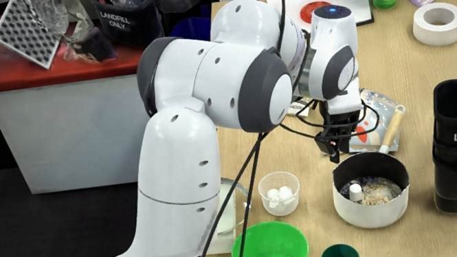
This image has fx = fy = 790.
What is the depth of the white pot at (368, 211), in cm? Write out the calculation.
True size ≈ 15.7 cm
Opposite edges: (332, 169), (404, 165)
Size in pixels = √((404 − 332)² + (169 − 165)²) = 72 px
Distance from the camera = focal length × true size / size in pixels = 790 × 15.7 / 72 = 172.3 cm
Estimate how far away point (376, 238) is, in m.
1.685
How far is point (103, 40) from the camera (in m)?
2.537
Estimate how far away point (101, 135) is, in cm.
273.9
